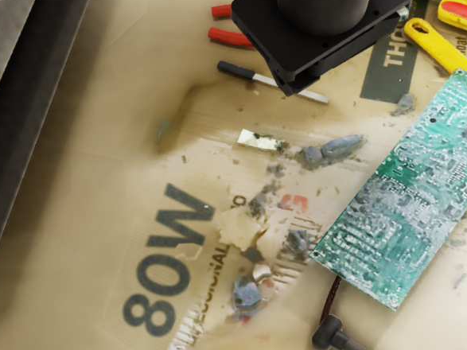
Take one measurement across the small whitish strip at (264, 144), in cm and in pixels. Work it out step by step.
True span ≈ 3.9 cm
Edge pixels: (239, 136), (281, 150)
Apparent span = √((281 - 239)² + (150 - 136)²) = 44 px
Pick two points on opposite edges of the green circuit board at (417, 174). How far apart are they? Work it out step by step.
True span ≈ 7.1 cm
Edge pixels: (388, 154), (466, 209)
Apparent span = √((466 - 388)² + (209 - 154)²) = 95 px
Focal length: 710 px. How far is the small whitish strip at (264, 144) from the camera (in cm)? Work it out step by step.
Distance from the camera = focal length × true span / apparent span = 710 × 3.9 / 44 = 62.9 cm
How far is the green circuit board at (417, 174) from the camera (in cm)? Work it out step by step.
Distance from the camera = focal length × true span / apparent span = 710 × 7.1 / 95 = 53.1 cm
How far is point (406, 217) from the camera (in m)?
0.523
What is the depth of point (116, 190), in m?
0.615
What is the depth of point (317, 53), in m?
0.436
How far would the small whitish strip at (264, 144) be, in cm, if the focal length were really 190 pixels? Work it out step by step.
Distance from the camera = focal length × true span / apparent span = 190 × 3.9 / 44 = 16.8 cm
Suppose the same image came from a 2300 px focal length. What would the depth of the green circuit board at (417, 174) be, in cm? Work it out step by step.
Distance from the camera = focal length × true span / apparent span = 2300 × 7.1 / 95 = 171.9 cm
